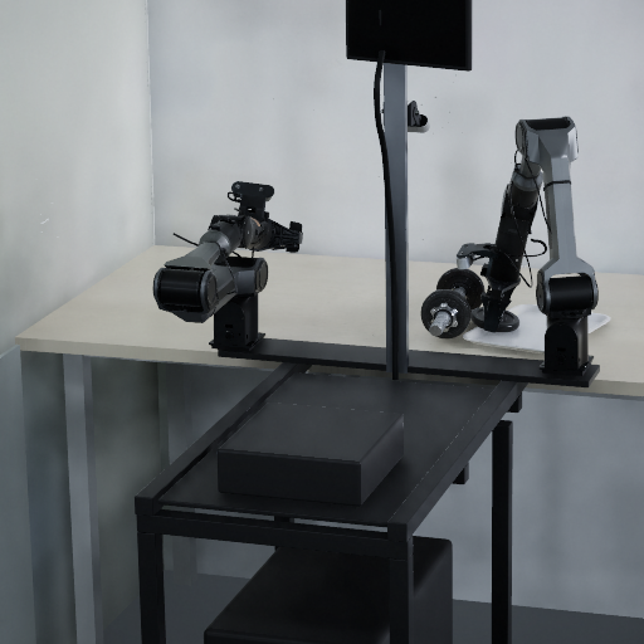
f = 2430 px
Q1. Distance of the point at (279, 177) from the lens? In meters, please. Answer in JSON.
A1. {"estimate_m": 5.10}

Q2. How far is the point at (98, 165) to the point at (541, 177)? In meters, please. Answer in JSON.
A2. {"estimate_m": 0.99}

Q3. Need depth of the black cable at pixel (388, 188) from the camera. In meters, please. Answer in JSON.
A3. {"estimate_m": 4.11}

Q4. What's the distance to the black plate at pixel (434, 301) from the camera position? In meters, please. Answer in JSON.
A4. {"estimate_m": 4.50}

